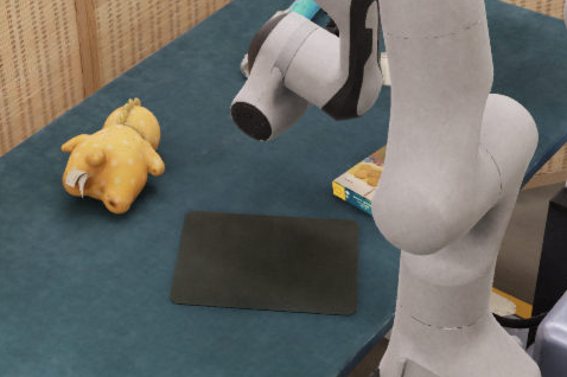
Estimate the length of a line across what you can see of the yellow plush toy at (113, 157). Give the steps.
Physical span ≈ 11.7 cm
Edges: (96, 132), (138, 194)
Apparent span = √((138 − 96)² + (194 − 132)²) = 75 px
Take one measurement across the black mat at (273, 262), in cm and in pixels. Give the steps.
Physical span ≈ 26.2 cm
Edges: (176, 257), (358, 268)
Apparent span = √((358 − 176)² + (268 − 257)²) = 182 px
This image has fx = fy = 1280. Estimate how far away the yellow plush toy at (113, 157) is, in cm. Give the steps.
Depth = focal length × physical span / apparent span = 1280 × 11.7 / 75 = 199.7 cm
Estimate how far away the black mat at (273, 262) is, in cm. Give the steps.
Depth = focal length × physical span / apparent span = 1280 × 26.2 / 182 = 184.3 cm
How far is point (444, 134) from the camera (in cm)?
137.4
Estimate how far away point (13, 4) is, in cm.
243.4
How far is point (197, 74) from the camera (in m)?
2.294
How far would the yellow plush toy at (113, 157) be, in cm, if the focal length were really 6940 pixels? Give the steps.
Depth = focal length × physical span / apparent span = 6940 × 11.7 / 75 = 1082.6 cm
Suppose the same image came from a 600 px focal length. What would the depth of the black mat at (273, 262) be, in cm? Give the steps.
Depth = focal length × physical span / apparent span = 600 × 26.2 / 182 = 86.4 cm
